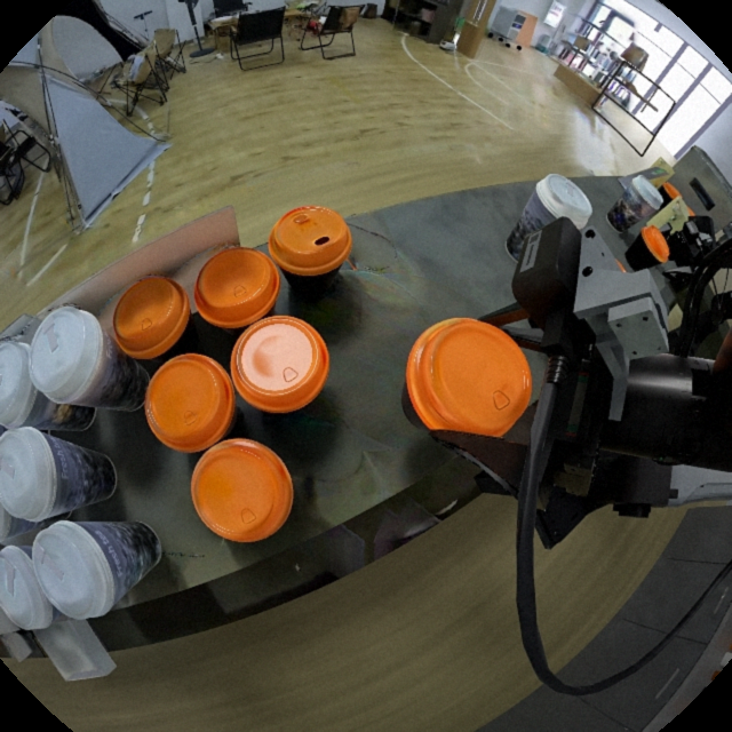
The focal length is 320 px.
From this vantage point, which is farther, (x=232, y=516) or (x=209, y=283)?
(x=209, y=283)

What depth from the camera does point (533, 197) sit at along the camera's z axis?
1.172ft

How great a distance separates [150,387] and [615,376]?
317 millimetres

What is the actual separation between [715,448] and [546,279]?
0.122 metres

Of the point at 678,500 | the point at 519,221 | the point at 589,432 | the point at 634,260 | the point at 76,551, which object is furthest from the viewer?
the point at 634,260

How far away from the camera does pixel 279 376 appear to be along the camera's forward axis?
25.5cm

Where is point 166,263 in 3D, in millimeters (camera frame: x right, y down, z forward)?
(-204, -104, 274)

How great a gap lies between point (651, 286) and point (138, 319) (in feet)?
1.148

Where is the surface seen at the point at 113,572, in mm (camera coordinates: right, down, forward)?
(-202, 166, 164)

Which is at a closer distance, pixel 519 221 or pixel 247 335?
pixel 247 335

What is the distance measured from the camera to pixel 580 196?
0.335 m

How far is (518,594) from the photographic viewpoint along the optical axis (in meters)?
0.073

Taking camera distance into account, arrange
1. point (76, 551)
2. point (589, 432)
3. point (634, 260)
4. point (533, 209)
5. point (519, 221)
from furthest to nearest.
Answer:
point (634, 260) > point (519, 221) > point (533, 209) > point (76, 551) > point (589, 432)

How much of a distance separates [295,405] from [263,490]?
76mm

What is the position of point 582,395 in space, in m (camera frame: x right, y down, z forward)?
(0.100, 0.013, 0.125)

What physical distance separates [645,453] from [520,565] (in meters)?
0.104

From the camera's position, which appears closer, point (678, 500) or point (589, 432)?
point (589, 432)

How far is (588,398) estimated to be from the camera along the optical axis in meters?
0.123

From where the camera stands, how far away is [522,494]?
0.273ft

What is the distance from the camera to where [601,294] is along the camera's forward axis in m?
0.081

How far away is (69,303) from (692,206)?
1.567 m

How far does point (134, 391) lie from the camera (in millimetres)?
285

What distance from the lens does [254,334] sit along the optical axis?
0.268 m
